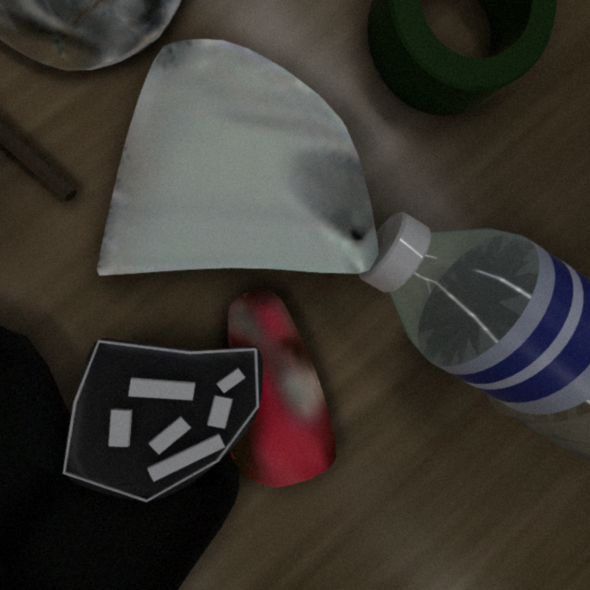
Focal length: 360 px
spatial distance the thin dark rod @ [29, 157] to the red sachet @ [303, 427]: 14.1 centimeters
the thin dark rod @ [29, 157] distance to camera: 12.4 centimeters
camera-to-pixel [152, 2] distance: 12.8 centimeters
true distance pixel [152, 2] to the white wedge @ [257, 159]: 7.2 centimeters
measured depth of the green tape roll @ [432, 70]: 12.9 centimeters
the green tape roll @ [432, 70] → pixel [521, 363] length: 10.4 centimeters
straight-line distance pixel [228, 24] to pixel [174, 260]: 9.7 centimeters
